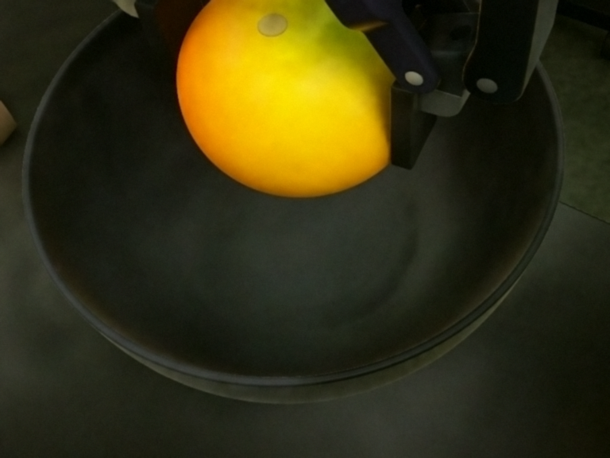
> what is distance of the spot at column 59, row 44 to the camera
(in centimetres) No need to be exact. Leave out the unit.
37
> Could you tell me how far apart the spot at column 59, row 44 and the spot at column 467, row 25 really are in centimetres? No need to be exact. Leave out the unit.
25
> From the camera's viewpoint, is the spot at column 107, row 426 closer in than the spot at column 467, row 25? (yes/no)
no
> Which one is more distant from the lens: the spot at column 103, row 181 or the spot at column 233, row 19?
spot at column 103, row 181
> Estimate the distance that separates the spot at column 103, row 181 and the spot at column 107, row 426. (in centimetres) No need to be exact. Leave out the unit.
9
